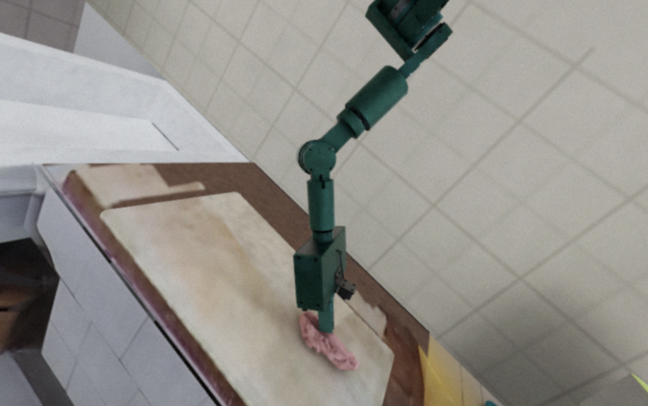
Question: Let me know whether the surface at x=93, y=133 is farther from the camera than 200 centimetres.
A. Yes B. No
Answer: B.

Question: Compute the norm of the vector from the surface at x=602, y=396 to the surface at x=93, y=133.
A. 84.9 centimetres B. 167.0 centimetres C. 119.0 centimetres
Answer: B.

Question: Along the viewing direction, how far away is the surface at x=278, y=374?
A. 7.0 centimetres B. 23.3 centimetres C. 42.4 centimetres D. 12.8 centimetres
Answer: C.

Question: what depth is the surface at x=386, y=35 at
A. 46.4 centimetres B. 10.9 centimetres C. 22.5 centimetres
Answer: A.

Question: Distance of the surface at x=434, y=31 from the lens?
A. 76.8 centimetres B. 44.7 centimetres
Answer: B.

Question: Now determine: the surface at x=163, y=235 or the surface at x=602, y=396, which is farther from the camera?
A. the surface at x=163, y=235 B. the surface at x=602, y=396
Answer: B.

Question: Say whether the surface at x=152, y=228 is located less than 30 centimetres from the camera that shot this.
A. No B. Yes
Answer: A.

